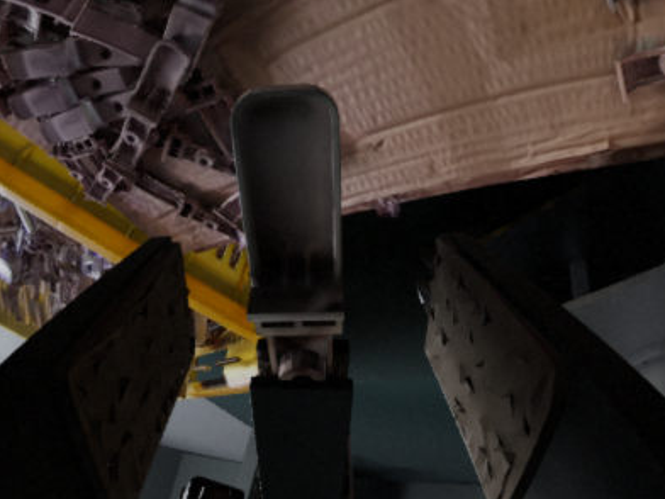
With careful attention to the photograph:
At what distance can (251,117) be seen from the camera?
0.260 ft

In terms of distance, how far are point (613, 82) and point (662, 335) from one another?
33.1 centimetres

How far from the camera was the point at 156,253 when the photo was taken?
70mm

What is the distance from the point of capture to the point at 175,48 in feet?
0.608

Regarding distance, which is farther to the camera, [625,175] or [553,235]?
[553,235]

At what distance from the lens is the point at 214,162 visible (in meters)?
0.263

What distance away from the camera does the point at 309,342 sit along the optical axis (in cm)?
10.6

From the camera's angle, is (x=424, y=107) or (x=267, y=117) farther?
(x=424, y=107)

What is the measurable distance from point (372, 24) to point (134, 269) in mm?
171

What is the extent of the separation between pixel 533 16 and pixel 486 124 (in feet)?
0.210

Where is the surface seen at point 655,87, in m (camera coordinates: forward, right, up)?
(0.161, 0.156, 0.084)

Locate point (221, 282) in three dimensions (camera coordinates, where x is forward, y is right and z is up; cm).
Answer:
(44.3, -11.6, -3.4)

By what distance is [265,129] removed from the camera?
8.1 cm

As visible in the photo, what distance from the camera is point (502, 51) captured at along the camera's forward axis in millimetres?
178

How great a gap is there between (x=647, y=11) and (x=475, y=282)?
181 millimetres

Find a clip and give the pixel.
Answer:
[284,279]

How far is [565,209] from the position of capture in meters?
0.452

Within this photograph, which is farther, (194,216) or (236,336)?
(236,336)
